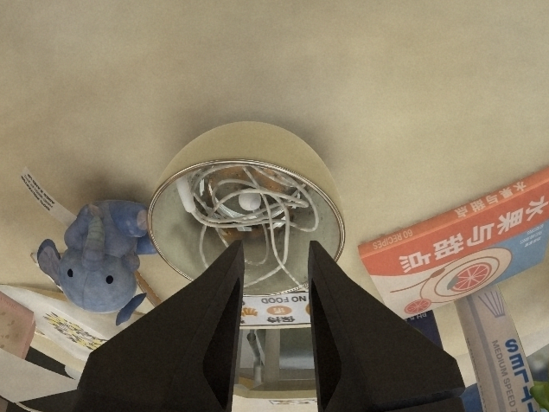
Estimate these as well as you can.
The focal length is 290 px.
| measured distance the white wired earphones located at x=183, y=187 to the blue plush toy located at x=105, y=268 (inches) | 4 |
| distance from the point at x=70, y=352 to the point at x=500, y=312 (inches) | 36 |
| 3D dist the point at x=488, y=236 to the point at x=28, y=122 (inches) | 16 |
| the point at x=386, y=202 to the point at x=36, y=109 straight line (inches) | 11 |
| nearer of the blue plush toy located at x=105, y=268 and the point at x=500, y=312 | blue plush toy located at x=105, y=268 |
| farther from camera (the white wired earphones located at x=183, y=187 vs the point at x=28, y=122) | point at x=28, y=122 |
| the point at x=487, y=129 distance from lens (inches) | 7 |
